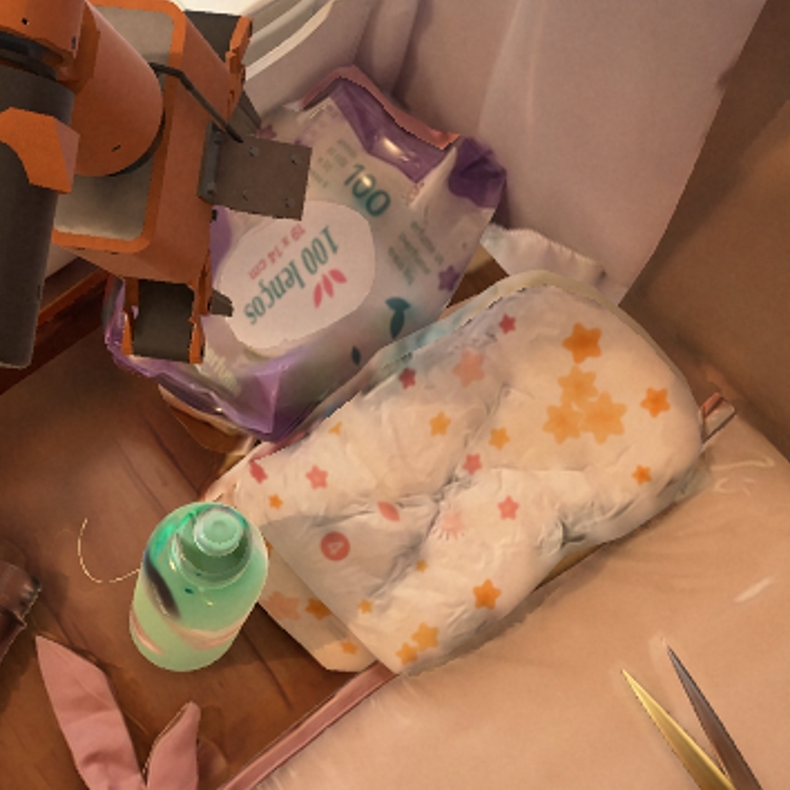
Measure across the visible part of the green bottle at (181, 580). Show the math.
Real size ≈ 5.3 cm
Endpoints: (140, 564), (252, 609)
Size in pixels = √((252 − 140)² + (609 − 564)²) = 121 px
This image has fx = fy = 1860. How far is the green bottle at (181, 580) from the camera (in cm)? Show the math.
Depth = focal length × real size ÷ size in pixels = 1860 × 5.3 ÷ 121 = 81.5 cm
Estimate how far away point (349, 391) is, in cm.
90.2
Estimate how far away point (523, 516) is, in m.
0.880
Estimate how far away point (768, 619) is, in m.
0.877
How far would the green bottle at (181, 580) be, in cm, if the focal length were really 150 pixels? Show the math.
Depth = focal length × real size ÷ size in pixels = 150 × 5.3 ÷ 121 = 6.6 cm
